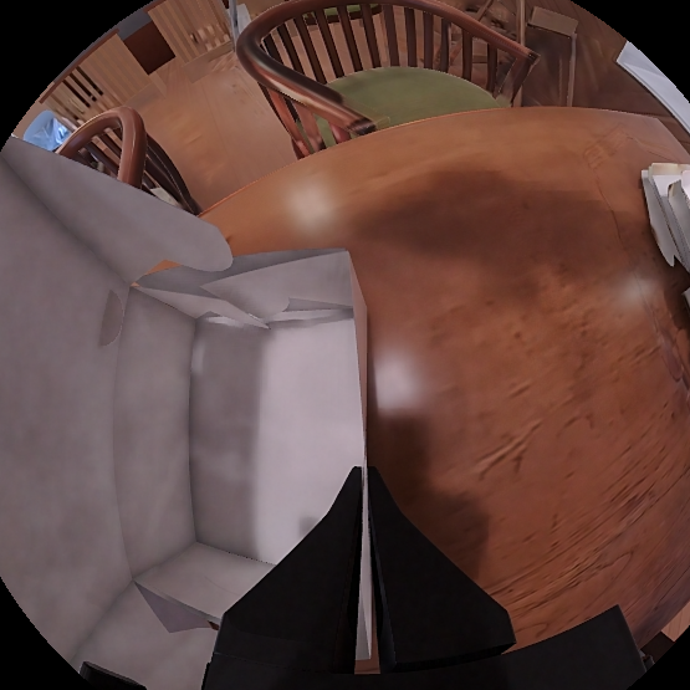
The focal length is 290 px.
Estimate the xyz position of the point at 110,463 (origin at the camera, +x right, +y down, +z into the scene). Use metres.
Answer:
(-0.114, 0.054, 0.098)

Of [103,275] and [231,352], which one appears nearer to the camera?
[103,275]

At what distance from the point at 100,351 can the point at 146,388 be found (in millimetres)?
42

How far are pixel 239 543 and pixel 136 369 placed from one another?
125 mm

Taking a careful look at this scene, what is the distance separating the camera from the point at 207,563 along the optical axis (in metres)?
0.128

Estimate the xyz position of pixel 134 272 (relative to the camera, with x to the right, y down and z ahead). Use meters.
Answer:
(-0.095, -0.034, 0.104)

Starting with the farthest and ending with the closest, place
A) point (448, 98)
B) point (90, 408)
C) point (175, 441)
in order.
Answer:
point (448, 98) > point (175, 441) > point (90, 408)

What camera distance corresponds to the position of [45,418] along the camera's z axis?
2.30 inches

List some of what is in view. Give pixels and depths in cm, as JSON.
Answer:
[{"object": "chair", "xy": [297, 95], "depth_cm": 32.2}]

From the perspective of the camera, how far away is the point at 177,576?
0.350ft

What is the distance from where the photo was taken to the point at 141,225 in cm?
7.0

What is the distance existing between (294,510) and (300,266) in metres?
0.132

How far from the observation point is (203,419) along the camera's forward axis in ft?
0.550

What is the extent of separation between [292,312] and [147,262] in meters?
0.091

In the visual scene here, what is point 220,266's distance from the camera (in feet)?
0.340

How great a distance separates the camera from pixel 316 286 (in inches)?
4.99

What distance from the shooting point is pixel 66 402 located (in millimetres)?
72

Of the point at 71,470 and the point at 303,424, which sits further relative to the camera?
the point at 303,424
